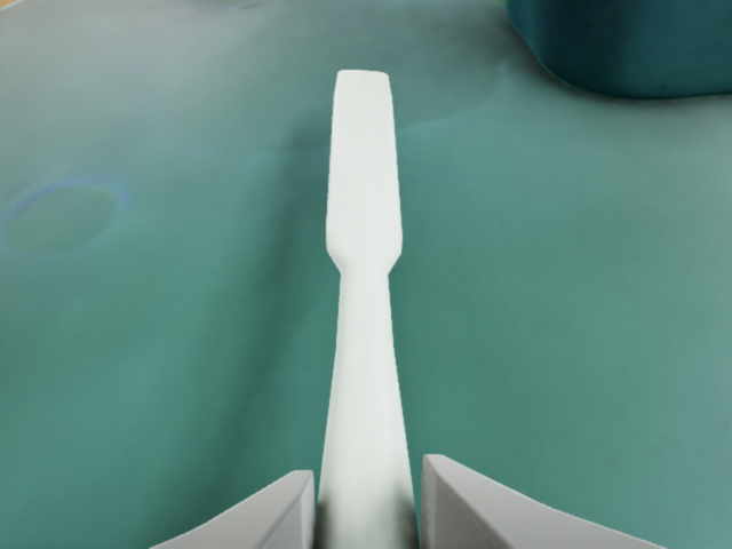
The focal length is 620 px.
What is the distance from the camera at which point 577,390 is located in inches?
5.62

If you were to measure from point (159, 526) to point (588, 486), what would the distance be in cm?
8.5

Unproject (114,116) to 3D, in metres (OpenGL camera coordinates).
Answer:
(-0.096, 0.061, -0.237)

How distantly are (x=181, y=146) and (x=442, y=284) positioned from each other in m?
0.112

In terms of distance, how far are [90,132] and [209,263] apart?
0.093 meters

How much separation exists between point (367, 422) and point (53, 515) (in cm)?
7.3

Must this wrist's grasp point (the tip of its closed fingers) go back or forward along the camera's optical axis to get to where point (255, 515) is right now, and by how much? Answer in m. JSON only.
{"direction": "back", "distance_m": 0.029}

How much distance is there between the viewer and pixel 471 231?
0.607ft

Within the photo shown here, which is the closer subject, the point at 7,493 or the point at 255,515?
the point at 255,515

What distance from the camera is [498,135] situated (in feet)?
0.737

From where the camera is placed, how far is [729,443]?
0.132 metres

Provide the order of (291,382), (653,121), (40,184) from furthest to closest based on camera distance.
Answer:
(653,121) → (40,184) → (291,382)

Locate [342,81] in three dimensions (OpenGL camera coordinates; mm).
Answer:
(-7, 61, -198)

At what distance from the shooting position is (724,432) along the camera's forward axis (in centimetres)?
13.4

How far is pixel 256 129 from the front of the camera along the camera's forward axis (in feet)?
0.751

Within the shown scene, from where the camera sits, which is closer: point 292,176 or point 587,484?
point 587,484

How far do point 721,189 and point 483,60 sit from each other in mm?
116

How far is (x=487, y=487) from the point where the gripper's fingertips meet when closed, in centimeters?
3.2

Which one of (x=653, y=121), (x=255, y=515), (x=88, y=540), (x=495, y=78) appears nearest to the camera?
(x=255, y=515)

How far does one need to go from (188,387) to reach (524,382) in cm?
7.8

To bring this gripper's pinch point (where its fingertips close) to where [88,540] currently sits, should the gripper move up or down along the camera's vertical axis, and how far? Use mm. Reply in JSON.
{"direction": "down", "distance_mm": 18}

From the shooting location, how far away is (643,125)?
22.9 cm

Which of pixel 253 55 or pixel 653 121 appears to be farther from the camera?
pixel 253 55

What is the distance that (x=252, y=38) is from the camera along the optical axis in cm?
28.9

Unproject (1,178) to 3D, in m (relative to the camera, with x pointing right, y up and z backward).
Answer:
(-0.122, 0.032, -0.207)

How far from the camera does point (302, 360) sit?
15.0 centimetres

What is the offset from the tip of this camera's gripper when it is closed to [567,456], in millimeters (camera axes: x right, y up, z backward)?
(42, -6, -42)
